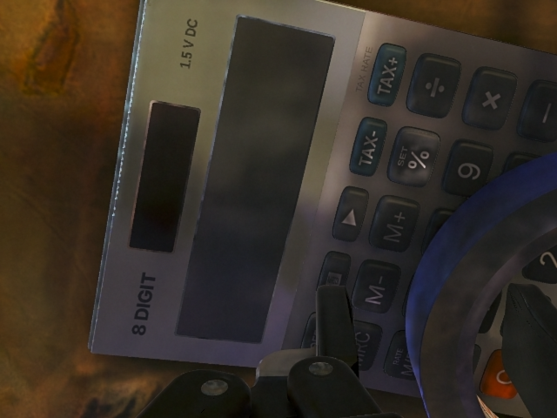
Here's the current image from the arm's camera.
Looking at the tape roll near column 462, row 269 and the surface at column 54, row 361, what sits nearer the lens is the tape roll near column 462, row 269.
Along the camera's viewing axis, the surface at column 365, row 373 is 18.9 cm out.
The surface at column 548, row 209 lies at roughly 14.7 cm from the camera.
